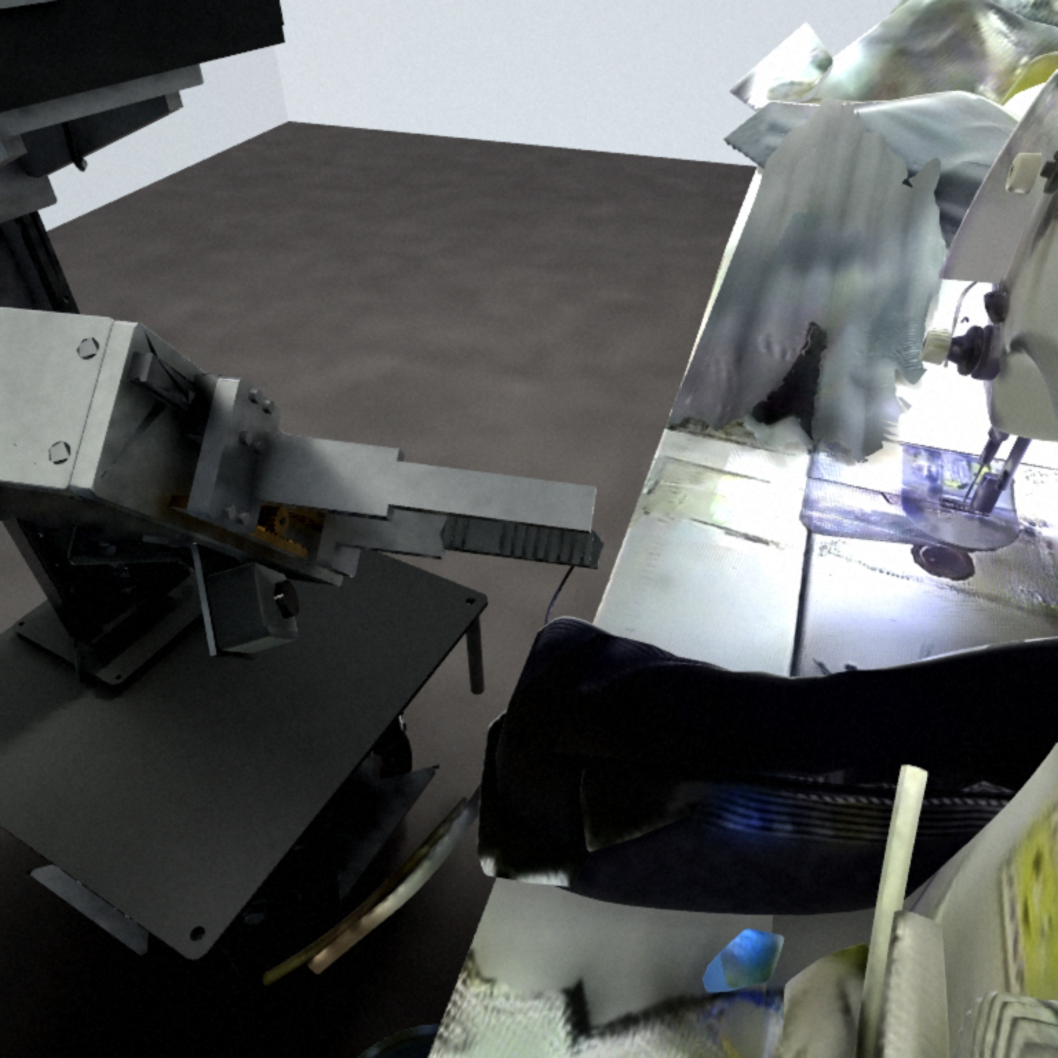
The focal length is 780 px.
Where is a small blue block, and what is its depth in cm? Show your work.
Position in the image: (750, 951)
Edges: (707, 967), (781, 949)
Size in pixels = √((781 - 707)² + (967 - 949)²) = 76 px
Physical size ≈ 2.7 cm
Depth = focal length × physical size / size in pixels = 780 × 2.7 / 76 = 27.7 cm
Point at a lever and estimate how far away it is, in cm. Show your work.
Position in the image: (907, 1020)
Edges: (883, 983), (946, 983)
Size in pixels = 946 - 883 = 63 px
Physical size ≈ 1.7 cm
Depth = focal length × physical size / size in pixels = 780 × 1.7 / 63 = 21.0 cm
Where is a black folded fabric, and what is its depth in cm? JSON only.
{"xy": [783, 739], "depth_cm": 30.2}
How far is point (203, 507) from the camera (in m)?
0.20
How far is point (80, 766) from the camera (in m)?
0.82
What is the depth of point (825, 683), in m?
0.33
